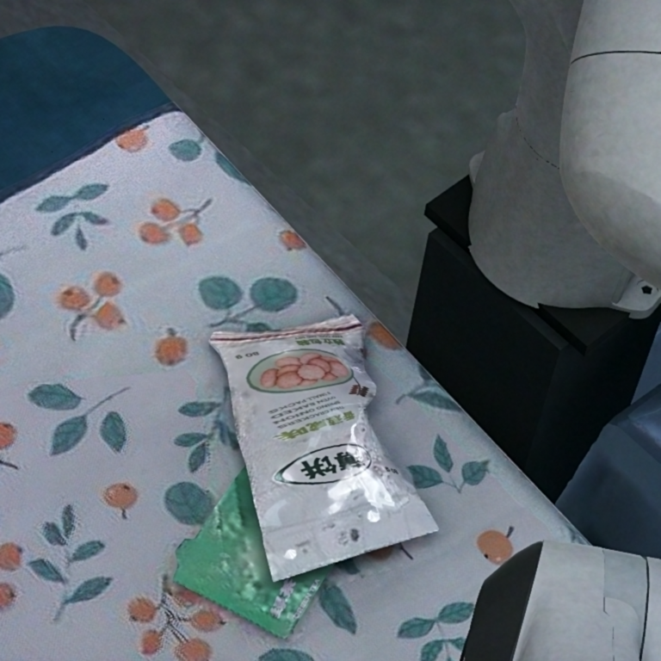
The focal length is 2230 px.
Q1. Give me the range from the camera to the white snack bag near (321, 421). Measure in meters. Just the number.
A1. 1.53

Q2. Give me the range from the camera to the spot at (410, 356). Measure in meters. Just the number.
A2. 1.63

Q3. Give me the range from the camera to the spot at (511, 228). Measure in meters. Just the number.
A3. 1.63

Q4. Give me the range from the camera to the spot at (466, 503). Measure in meters. Just the number.
A4. 1.56

Q5. Give me the range from the camera to the spot at (59, 288). Measure in meters. Just the number.
A5. 1.64

Q6. Give me the range from the camera to the spot at (402, 543). Measure in meters. Just the number.
A6. 1.54

Q7. Say the depth of the spot at (187, 236). Measure in meters. Just the number.
A7. 1.68

Q8. The spot at (114, 304) is how far from the camera, in meters? Just the number.
A8. 1.64

